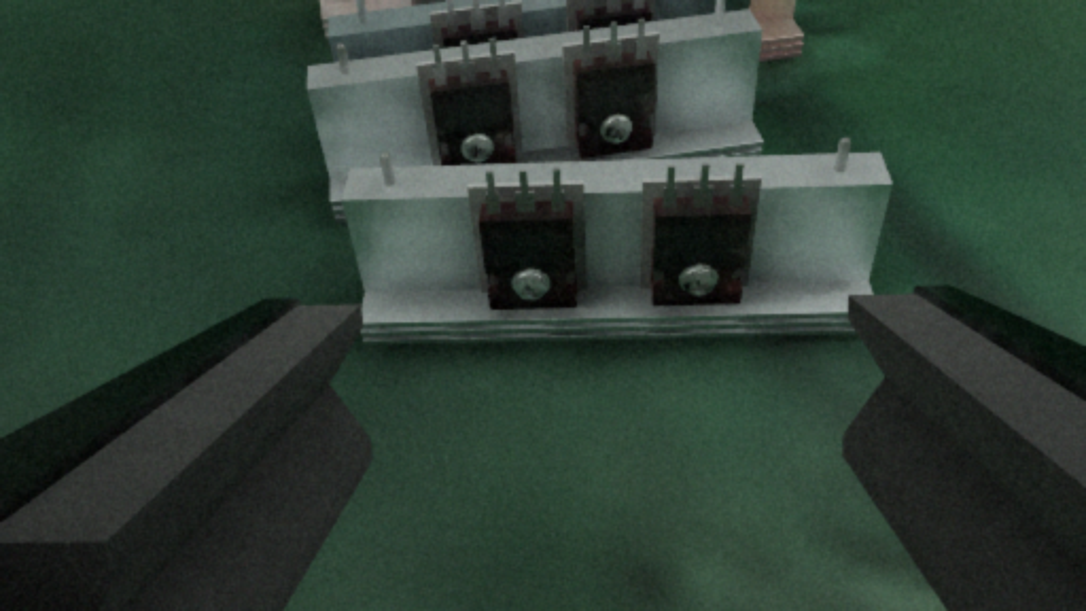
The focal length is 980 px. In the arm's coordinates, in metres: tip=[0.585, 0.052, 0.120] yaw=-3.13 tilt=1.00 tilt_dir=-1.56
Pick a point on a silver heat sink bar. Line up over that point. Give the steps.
Silver heat sink bar: pixel (520, 223)
Where the gripper would land: (605, 553)
Offset right in the picture: about -0.012 m
Offset up in the picture: about 0.046 m
Picture right, in the arm's axes = (cos(yaw), sin(yaw)) = (cos(-3.13), sin(-3.13)) = (-1.000, -0.012)
Picture up, in the arm's axes = (-sin(yaw), cos(yaw)) = (0.012, -1.000)
Move = offset right * picture right + offset up * picture up = -0.012 * (-1.000, -0.012) + 0.046 * (0.012, -1.000) = (0.013, -0.046) m
Target = tip + move = (0.585, 0.052) + (0.013, -0.046) = (0.598, 0.006) m
Length of the move = sqrt(0.013^2 + (-0.046)^2) = 0.048 m
Lined up before the move (within 0.02 m)? 0.048 >= 0.02, so no
